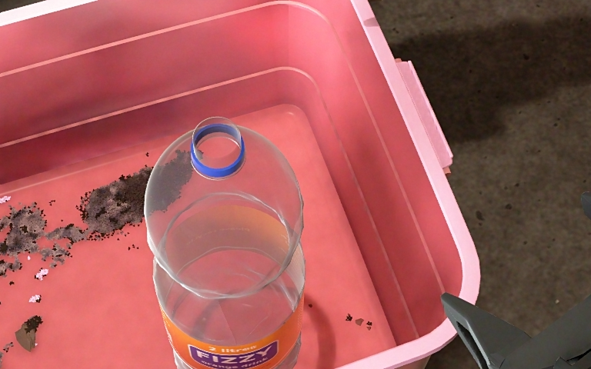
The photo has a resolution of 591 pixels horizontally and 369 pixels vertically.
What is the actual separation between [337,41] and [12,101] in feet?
0.86

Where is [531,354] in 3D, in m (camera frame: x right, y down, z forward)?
(0.098, 0.071, 0.490)

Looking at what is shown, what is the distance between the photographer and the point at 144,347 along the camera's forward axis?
0.97 m

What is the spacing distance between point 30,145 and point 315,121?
0.25 m

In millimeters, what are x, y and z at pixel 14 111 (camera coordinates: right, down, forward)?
(-228, -59, 951)

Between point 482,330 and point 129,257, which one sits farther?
point 129,257

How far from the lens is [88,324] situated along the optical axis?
981mm

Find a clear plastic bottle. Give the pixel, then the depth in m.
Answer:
(239, 240), 0.666 m

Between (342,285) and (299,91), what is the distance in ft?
0.59

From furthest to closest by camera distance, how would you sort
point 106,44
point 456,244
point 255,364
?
point 106,44, point 255,364, point 456,244

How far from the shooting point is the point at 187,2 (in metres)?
0.91

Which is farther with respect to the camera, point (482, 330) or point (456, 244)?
point (456, 244)

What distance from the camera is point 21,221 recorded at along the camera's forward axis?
101.3 centimetres

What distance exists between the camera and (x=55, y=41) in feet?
2.94

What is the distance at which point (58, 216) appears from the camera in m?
1.02

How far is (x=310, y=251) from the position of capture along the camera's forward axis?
1.01 metres

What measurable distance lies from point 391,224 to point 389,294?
75mm

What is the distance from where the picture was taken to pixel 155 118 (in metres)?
1.02
